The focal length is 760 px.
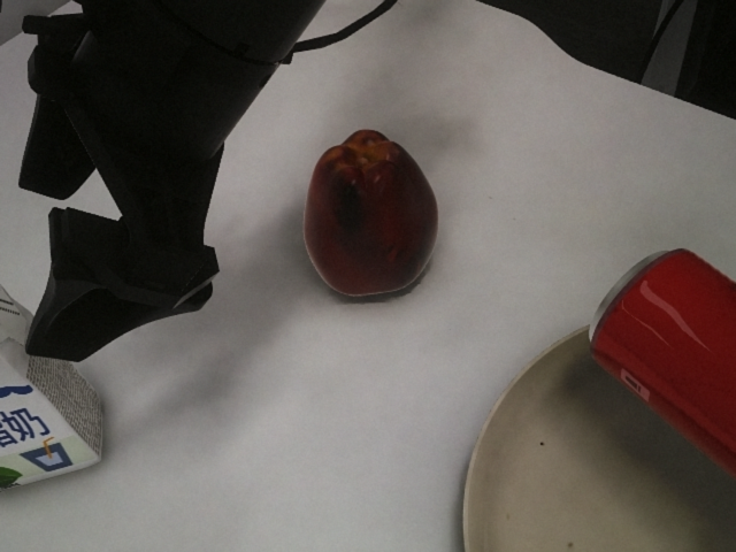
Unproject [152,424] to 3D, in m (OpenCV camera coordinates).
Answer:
(-0.113, 0.078, 0.396)

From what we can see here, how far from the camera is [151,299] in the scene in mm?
236

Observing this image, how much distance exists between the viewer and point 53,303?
0.819 ft

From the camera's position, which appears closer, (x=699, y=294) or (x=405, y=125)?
(x=699, y=294)

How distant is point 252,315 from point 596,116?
0.25 metres

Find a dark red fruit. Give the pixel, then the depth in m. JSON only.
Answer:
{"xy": [346, 215], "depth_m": 0.377}

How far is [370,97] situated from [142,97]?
310mm

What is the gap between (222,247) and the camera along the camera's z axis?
464 mm

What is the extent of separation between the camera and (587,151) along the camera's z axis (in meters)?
0.47

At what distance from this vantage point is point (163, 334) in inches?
16.95

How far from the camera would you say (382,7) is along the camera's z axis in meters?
0.34

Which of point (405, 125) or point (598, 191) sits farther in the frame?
point (405, 125)

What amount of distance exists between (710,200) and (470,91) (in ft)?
0.57

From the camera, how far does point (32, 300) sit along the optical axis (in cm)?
45.9

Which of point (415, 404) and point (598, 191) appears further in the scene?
point (598, 191)

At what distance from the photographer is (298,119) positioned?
52.7 centimetres

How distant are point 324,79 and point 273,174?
96 millimetres

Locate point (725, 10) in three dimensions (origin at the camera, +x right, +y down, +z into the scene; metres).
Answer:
(0.317, -0.236, 0.674)
